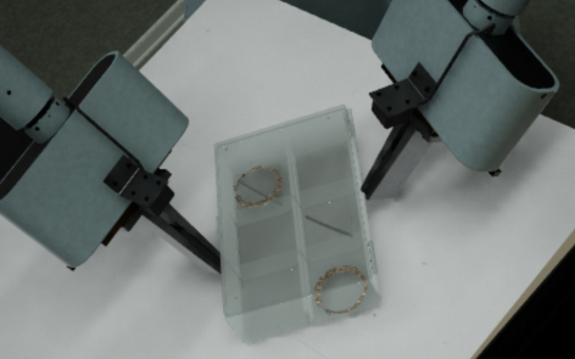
(1) Which has more distance from the camera: the spot at pixel (483, 230) or the spot at pixel (255, 17)?
Solution: The spot at pixel (255, 17)
(2) Which has more distance from the camera: the translucent divided box at (305, 237) or the spot at pixel (305, 40)?
Solution: The spot at pixel (305, 40)
(3) Which has more distance from the camera: the spot at pixel (363, 332) or the spot at pixel (334, 57)?
Solution: The spot at pixel (334, 57)
